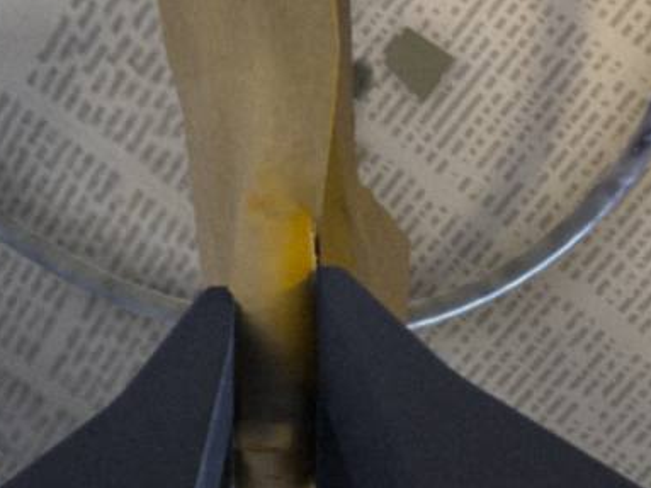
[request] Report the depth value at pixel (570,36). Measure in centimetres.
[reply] 27.9 cm.
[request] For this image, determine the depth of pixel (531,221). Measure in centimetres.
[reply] 28.4 cm.
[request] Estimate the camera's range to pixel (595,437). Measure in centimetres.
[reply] 28.9 cm.
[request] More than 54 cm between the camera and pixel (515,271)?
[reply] No.
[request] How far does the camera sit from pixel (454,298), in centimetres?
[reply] 26.6 cm.
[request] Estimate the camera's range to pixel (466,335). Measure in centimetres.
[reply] 28.9 cm.
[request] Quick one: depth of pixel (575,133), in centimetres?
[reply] 28.1 cm.
